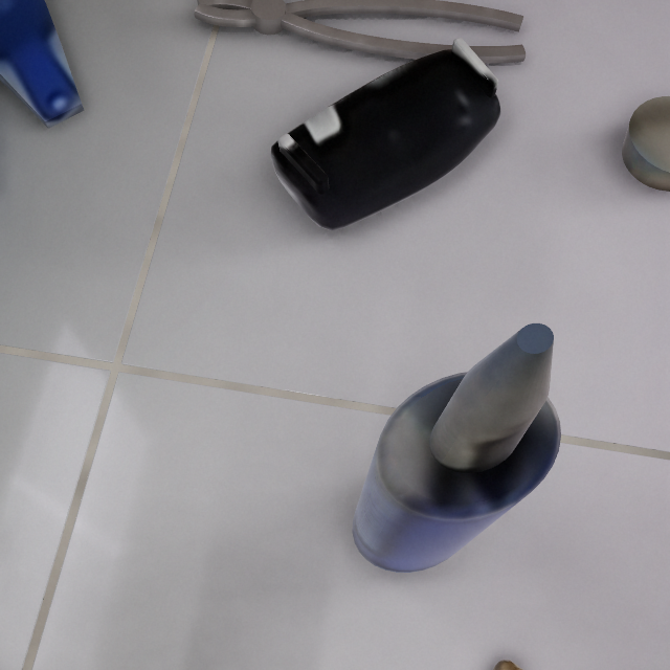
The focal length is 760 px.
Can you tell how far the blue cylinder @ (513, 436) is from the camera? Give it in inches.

Estimated at 6.8 in.

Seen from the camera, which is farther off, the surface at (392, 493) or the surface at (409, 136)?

the surface at (409, 136)

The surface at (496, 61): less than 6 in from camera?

Nope.

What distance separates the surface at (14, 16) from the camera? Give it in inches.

Depth: 14.9 in.

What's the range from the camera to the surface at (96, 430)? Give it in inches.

Close to 12.1 in.

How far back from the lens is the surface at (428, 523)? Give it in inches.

7.9 in from the camera.

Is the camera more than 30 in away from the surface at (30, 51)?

Nope.

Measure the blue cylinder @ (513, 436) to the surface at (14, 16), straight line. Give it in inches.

It's about 13.3 in.

